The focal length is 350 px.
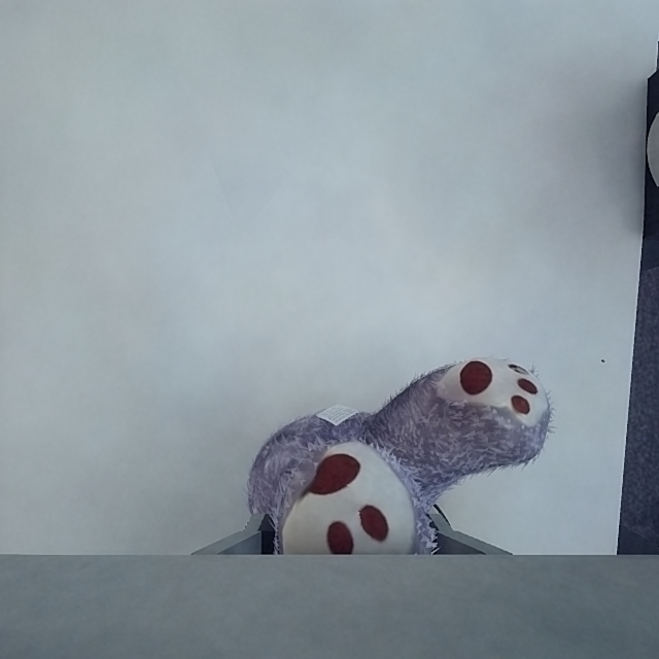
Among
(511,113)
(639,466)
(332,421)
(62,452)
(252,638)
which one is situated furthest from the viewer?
(639,466)

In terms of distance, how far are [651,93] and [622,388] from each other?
0.993ft

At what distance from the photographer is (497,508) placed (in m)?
0.33

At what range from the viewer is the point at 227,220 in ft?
1.16

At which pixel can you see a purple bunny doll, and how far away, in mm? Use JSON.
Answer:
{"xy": [437, 436], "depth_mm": 164}

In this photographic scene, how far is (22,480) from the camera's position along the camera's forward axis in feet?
1.09

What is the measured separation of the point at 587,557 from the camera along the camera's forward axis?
0.09 metres

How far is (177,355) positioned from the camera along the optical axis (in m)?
0.34

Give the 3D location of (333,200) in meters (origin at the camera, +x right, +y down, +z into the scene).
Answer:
(0.004, -0.130, 0.354)

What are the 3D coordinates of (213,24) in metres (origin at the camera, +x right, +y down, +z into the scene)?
(-0.122, -0.321, 0.368)

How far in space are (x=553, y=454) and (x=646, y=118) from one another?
1.166ft

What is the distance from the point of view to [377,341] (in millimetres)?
343

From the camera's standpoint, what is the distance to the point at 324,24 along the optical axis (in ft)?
1.21

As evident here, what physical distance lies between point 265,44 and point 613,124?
369 millimetres

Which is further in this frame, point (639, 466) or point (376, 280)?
point (639, 466)

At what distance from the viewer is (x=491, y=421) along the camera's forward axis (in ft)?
0.49

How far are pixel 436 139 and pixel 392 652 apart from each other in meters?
0.40

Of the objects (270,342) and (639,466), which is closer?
(270,342)
